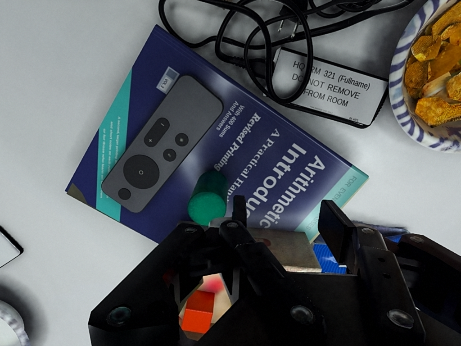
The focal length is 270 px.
**How wide does the dark grey remote measure?**
Approximately 4.6 cm

**What is the longest measurement of the dark grey remote?**
Approximately 13.9 cm

**Work out how far the coiled black cable near [363, 4] is from the camera's viewpoint.**
Approximately 24.3 cm

